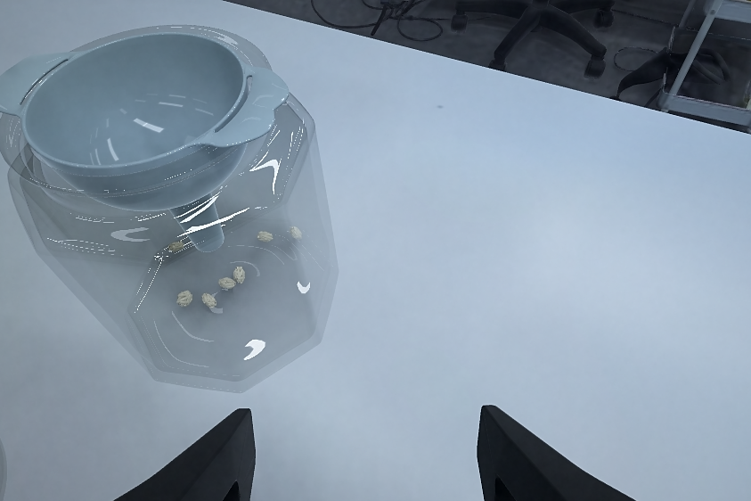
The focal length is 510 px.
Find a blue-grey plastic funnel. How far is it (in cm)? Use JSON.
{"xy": [113, 119], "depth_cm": 21.6}
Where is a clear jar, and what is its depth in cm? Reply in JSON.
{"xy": [153, 260], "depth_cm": 17.0}
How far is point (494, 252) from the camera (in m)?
0.305
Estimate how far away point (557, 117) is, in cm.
37.7
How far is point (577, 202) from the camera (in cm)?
32.6
